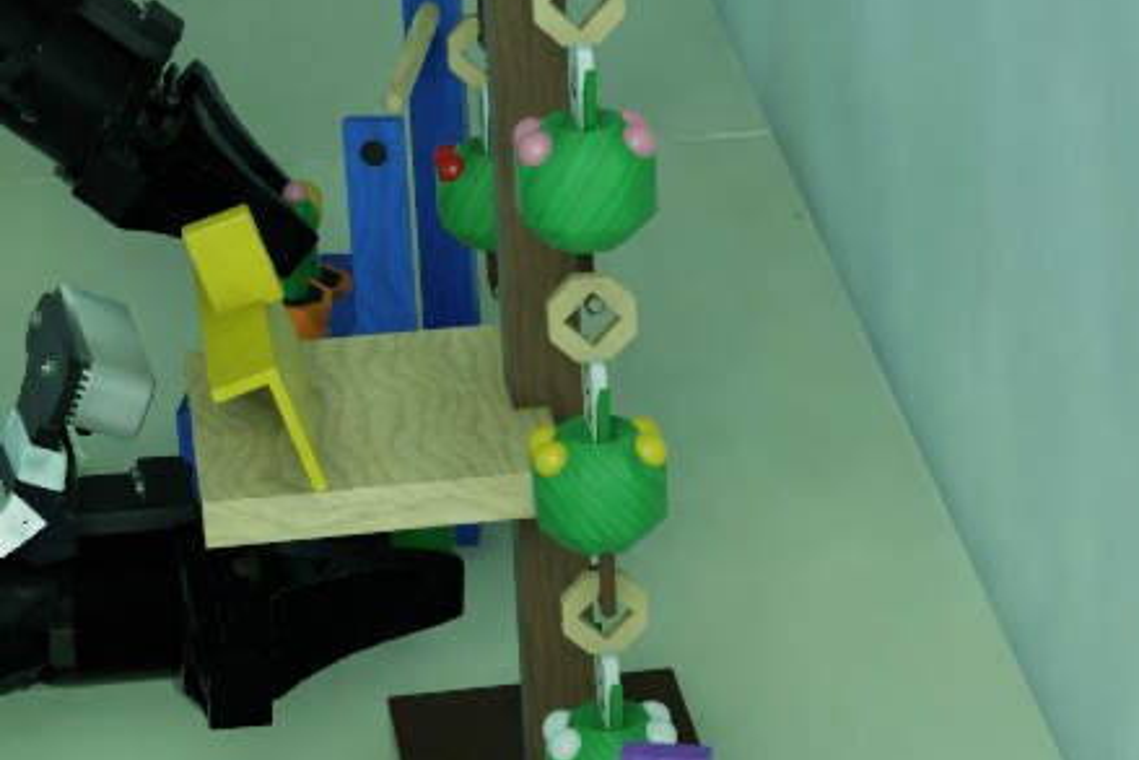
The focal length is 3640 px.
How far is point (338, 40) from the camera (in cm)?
201.1
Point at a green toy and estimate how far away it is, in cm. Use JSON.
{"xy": [603, 481], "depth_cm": 99.2}
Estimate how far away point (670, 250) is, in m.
1.71
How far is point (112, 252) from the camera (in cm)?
171.3
